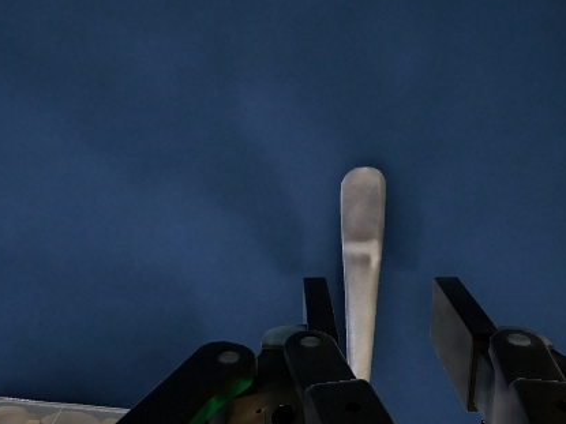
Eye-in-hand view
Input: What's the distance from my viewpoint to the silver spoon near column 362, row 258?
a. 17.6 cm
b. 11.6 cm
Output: a
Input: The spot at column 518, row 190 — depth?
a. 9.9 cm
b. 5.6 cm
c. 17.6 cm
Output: c
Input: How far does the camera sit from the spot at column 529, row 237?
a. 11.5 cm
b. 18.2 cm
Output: b
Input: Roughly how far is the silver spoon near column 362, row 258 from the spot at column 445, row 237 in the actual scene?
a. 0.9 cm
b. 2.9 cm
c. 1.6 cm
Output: b
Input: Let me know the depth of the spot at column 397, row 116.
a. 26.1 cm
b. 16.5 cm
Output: b
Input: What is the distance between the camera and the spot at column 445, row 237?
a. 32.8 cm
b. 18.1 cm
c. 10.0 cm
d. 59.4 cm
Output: b
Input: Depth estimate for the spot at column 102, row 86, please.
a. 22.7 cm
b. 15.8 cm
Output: b
